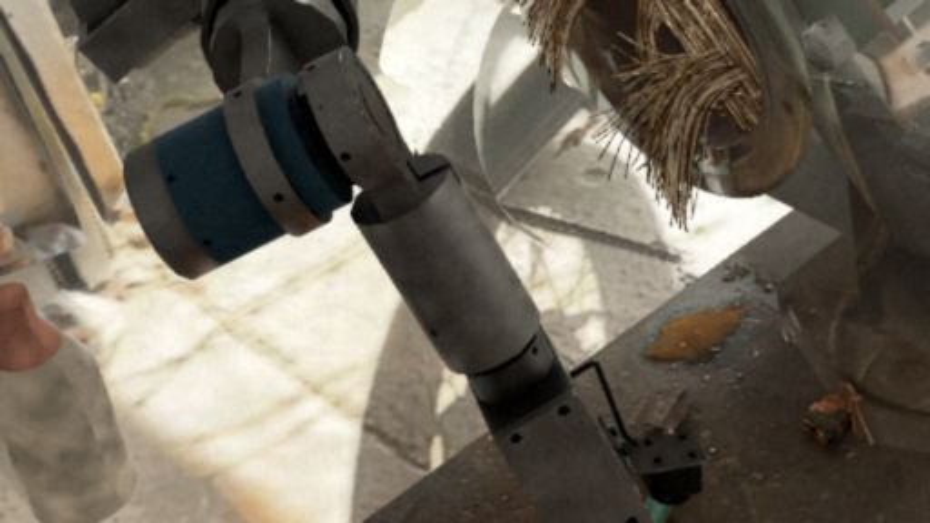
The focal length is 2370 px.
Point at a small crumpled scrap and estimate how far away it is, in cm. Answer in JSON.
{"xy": [832, 411], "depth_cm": 129.5}
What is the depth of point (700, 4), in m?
1.211
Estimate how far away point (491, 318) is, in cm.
98.6
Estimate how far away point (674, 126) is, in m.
1.217
